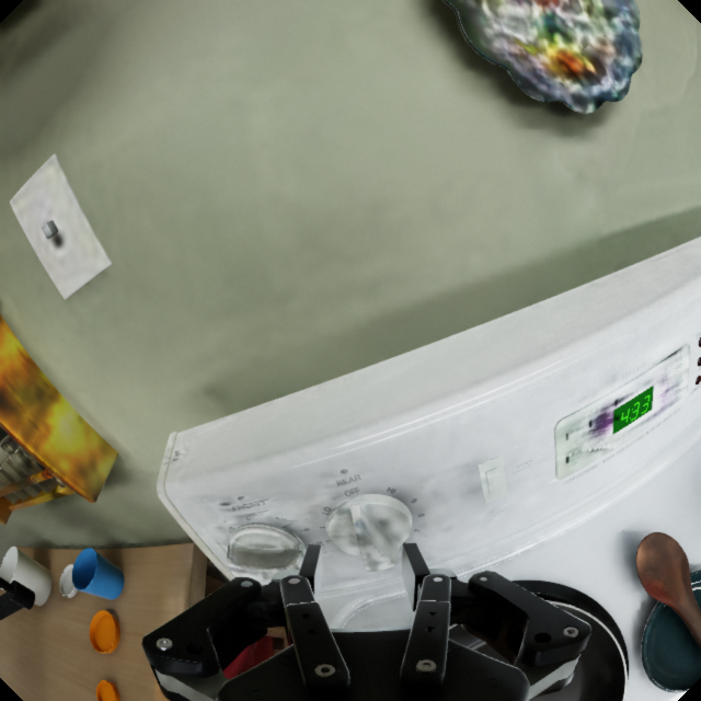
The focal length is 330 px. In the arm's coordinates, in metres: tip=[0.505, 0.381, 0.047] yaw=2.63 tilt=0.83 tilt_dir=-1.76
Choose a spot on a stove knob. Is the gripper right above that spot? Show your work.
Stove knob: at (376, 530)
Going straight down, the gripper lands at: (374, 569)
Offset right in the image: about 0.007 m
Offset up in the image: about 0.019 m
Image right, in the arm's axes = (cos(yaw), sin(yaw)) = (cos(2.63), sin(2.63)) = (-0.872, 0.490)
Image up, in the arm's axes = (-sin(yaw), cos(yaw)) = (-0.490, -0.872)
Move = offset right * image right + offset up * image up = 0.007 * (-0.872, 0.490) + 0.019 * (-0.490, -0.872) = (-0.015, -0.013) m
New position = tip + move = (0.505, 0.381) + (-0.015, -0.013) = (0.490, 0.368) m
Length of the move = sqrt((-0.015)^2 + (-0.013)^2) = 0.01985 m
Lined up (within 0.02 m)? 0.01985 < 0.02, so yes
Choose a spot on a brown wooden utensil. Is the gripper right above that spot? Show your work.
Brown wooden utensil: at (656, 566)
Going straight down, the gripper lands at: (374, 569)
Offset right in the image: about 0.242 m
Offset up in the image: about -0.047 m
Image right, in the arm's axes = (cos(yaw), sin(yaw)) = (cos(2.63), sin(2.63)) = (-0.872, 0.490)
Image up, in the arm's axes = (-sin(yaw), cos(yaw)) = (-0.490, -0.872)
Move = offset right * image right + offset up * image up = 0.242 * (-0.872, 0.490) + (-0.047) * (-0.490, -0.872) = (-0.188, 0.160) m
New position = tip + move = (0.505, 0.381) + (-0.188, 0.160) = (0.317, 0.541) m
Length of the move = sqrt((-0.188)^2 + 0.160^2) = 0.247 m
Lined up (within 0.02 m)? 0.247 >= 0.02, so no
